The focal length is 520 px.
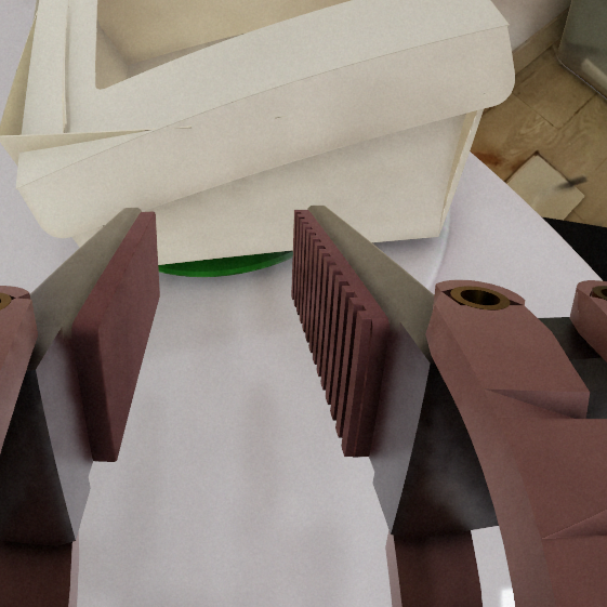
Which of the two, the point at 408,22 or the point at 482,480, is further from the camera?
the point at 408,22

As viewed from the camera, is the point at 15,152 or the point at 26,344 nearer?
the point at 26,344

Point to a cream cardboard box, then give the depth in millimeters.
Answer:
[289,16], 117 millimeters

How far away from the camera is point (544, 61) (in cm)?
124.4

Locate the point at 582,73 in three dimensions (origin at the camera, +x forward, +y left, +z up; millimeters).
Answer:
(1182, -767, 599)

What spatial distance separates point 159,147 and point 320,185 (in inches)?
1.91

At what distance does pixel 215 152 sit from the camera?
4.55 inches

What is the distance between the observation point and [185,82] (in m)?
0.12

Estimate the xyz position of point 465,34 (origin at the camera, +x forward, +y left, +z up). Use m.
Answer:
(0.103, -0.038, 0.059)

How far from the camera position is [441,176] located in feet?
0.49

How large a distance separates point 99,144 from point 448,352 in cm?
10.4

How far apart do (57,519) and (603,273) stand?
2.702 ft

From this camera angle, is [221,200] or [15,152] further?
[221,200]

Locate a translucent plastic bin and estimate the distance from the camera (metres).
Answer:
(591,53), 1.107 metres

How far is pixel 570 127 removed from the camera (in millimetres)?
1167

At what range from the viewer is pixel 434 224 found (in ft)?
0.58

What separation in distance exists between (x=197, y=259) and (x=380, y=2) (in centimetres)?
10.9

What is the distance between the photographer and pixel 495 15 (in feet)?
0.34

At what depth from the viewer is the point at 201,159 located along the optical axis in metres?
0.12
